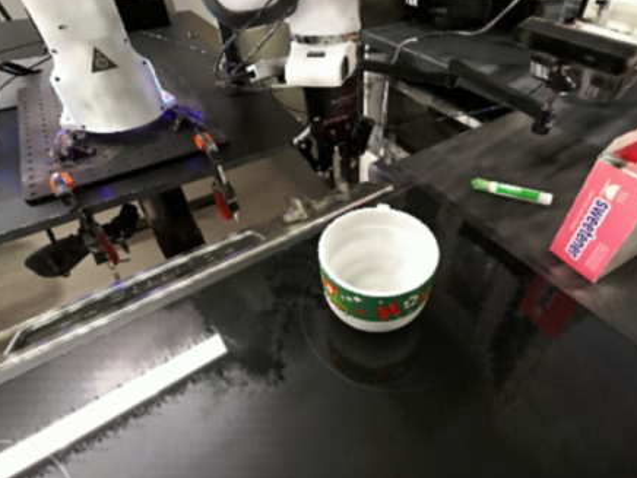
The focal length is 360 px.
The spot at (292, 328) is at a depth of 41 centimeters.
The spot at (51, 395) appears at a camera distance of 39 centimeters.
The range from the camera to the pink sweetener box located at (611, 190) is 35 centimeters.
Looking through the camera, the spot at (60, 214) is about 58 centimeters away.
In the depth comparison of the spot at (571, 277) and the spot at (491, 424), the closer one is the spot at (491, 424).
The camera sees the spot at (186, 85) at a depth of 88 centimeters.
